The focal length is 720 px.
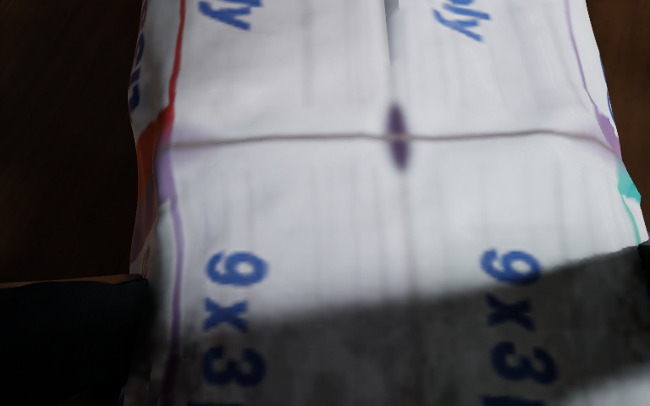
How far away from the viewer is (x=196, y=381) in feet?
0.229

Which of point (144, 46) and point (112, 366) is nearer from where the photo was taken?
point (112, 366)

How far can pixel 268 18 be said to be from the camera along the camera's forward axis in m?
0.088

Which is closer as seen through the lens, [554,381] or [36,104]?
[554,381]

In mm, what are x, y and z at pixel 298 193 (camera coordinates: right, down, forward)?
(-3, -1, 79)

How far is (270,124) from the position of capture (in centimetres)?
8.4

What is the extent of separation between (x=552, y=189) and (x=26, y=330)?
55 mm

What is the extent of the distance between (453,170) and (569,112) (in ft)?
0.053

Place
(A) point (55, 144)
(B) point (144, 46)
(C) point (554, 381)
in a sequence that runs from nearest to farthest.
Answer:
(C) point (554, 381)
(B) point (144, 46)
(A) point (55, 144)

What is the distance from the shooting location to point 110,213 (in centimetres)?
18.1

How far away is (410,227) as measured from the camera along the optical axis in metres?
0.078

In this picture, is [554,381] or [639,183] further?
[639,183]

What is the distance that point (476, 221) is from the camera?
0.260ft

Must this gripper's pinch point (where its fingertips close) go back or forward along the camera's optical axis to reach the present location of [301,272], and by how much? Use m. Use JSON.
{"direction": "back", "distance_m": 0.022}

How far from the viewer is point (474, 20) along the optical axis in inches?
3.61

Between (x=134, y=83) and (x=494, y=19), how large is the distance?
0.047 meters

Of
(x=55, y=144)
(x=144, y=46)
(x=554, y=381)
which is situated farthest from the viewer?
(x=55, y=144)

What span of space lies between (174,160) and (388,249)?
0.086ft

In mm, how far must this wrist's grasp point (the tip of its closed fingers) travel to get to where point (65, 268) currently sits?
104

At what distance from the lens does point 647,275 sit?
7.7cm

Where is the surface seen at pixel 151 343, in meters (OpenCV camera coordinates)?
(-0.018, 0.015, 0.075)

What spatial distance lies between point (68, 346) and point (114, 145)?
13.5 cm

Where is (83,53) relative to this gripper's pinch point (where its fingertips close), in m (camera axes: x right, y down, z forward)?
(-0.074, -0.056, 0.102)

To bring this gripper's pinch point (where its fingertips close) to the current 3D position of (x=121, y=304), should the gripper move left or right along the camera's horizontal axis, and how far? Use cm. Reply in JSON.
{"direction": "left", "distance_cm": 2.7}

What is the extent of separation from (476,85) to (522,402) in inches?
1.49

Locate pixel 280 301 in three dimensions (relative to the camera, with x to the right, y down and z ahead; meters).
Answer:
(-0.005, 0.010, 0.073)

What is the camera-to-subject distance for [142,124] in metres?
0.092
